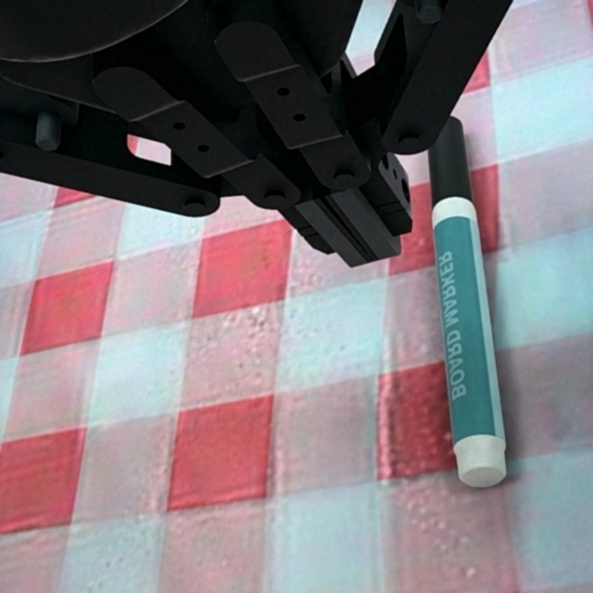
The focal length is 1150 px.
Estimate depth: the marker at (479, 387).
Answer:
350 millimetres.
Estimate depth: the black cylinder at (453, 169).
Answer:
407 millimetres.
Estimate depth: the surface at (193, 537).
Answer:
381 millimetres.
